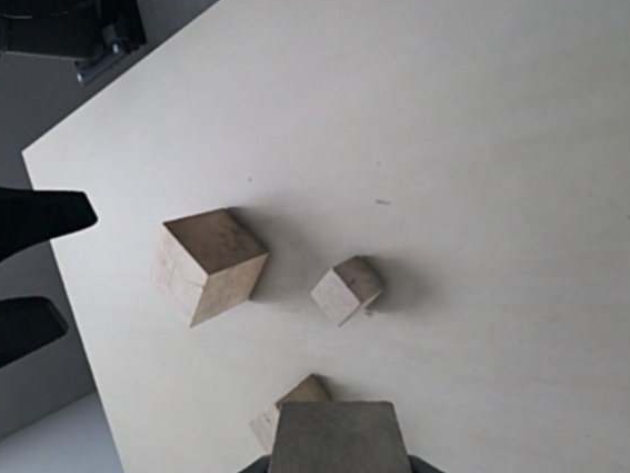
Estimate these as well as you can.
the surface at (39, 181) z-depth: 782 millimeters
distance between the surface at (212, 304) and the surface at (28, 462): 1014 millimeters
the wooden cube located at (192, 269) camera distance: 385 millimeters
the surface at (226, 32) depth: 394 millimeters
